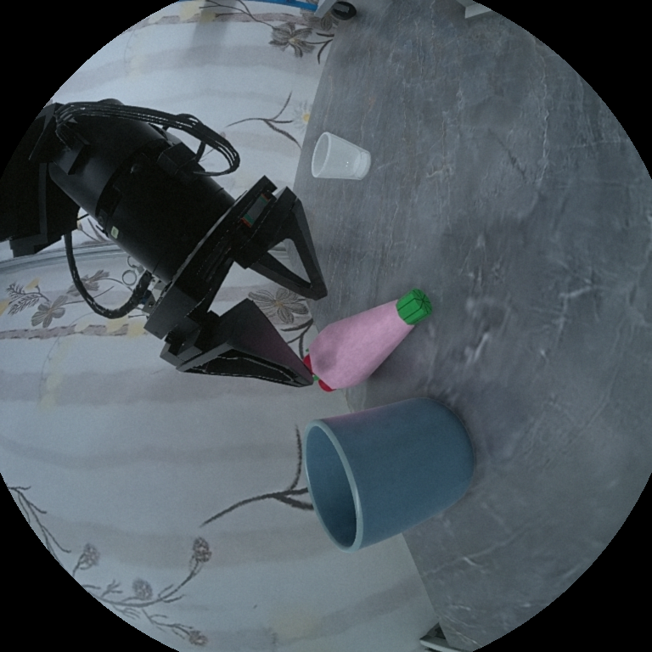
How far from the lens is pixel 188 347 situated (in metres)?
0.096

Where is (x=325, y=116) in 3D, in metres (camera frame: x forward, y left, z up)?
(0.282, 0.001, 0.321)

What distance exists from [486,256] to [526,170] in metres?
0.050

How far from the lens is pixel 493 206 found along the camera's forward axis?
9.2 centimetres

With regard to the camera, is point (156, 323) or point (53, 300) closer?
point (156, 323)

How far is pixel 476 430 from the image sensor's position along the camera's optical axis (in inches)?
4.15

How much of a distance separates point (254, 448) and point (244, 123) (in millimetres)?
574

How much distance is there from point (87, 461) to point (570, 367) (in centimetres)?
39.4

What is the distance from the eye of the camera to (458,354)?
12.1cm

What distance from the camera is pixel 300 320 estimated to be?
0.411 m

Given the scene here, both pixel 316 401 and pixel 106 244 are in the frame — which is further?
pixel 106 244

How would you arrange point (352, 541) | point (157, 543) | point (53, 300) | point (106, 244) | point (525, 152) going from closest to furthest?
point (525, 152)
point (352, 541)
point (157, 543)
point (53, 300)
point (106, 244)

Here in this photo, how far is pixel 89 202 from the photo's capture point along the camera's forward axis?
0.220 ft

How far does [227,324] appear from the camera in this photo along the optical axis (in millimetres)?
95

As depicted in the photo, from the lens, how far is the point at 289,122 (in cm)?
39.1

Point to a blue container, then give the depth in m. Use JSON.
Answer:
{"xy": [405, 441], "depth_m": 0.097}

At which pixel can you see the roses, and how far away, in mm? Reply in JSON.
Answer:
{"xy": [348, 340], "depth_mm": 163}

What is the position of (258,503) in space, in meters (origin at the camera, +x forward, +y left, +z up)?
(0.191, 0.066, -0.173)

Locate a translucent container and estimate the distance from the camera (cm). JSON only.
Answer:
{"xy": [331, 157], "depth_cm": 17.0}

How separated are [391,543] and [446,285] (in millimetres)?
250
